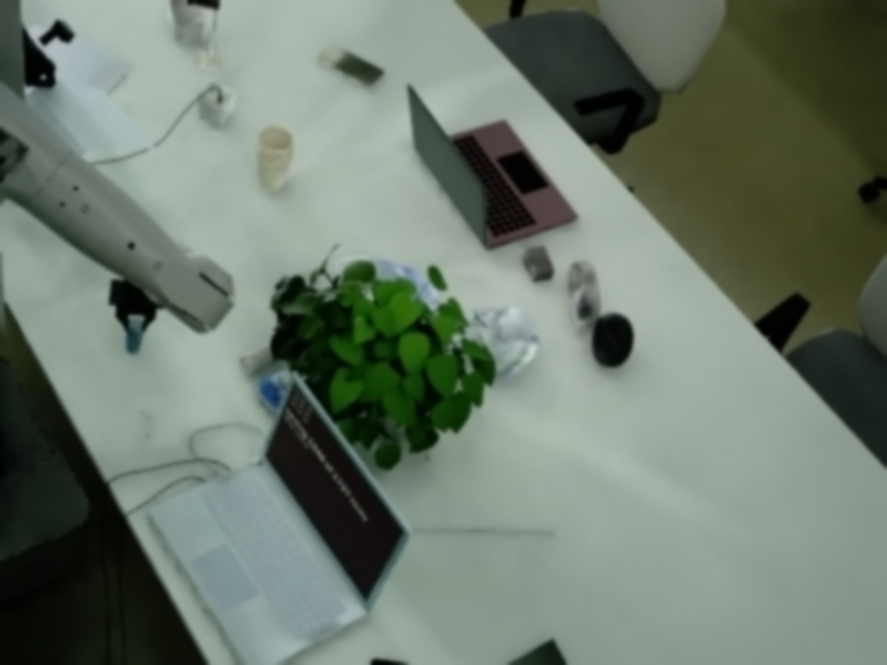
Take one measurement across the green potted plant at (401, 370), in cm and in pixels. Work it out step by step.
Actual span ≈ 41.2 cm
Edge pixels: (313, 270), (457, 434)
Apparent span = √((457 − 313)² + (434 − 270)²) = 218 px
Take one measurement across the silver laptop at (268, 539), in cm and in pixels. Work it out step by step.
Actual span ≈ 37.7 cm
Edge pixels: (196, 592), (365, 468)
Apparent span = √((365 − 196)² + (592 − 468)²) = 210 px
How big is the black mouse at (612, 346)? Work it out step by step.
Actual span ≈ 11.7 cm
Edge pixels: (612, 311), (612, 368)
Apparent span = 368 − 311 = 57 px
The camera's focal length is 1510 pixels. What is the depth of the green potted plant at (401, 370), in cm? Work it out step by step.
Depth = focal length × actual span / apparent span = 1510 × 41.2 / 218 = 285.4 cm
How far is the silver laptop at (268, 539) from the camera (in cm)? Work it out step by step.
Depth = focal length × actual span / apparent span = 1510 × 37.7 / 210 = 271.1 cm
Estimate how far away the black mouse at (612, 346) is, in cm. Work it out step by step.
Depth = focal length × actual span / apparent span = 1510 × 11.7 / 57 = 309.9 cm
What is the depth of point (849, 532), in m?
2.970
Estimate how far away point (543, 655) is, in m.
2.655
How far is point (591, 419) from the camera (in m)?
3.021
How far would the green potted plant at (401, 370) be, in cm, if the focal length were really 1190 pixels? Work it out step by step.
Depth = focal length × actual span / apparent span = 1190 × 41.2 / 218 = 224.9 cm
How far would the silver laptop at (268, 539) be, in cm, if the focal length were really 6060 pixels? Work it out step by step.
Depth = focal length × actual span / apparent span = 6060 × 37.7 / 210 = 1087.9 cm
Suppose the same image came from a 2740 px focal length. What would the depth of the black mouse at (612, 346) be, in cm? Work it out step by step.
Depth = focal length × actual span / apparent span = 2740 × 11.7 / 57 = 562.4 cm
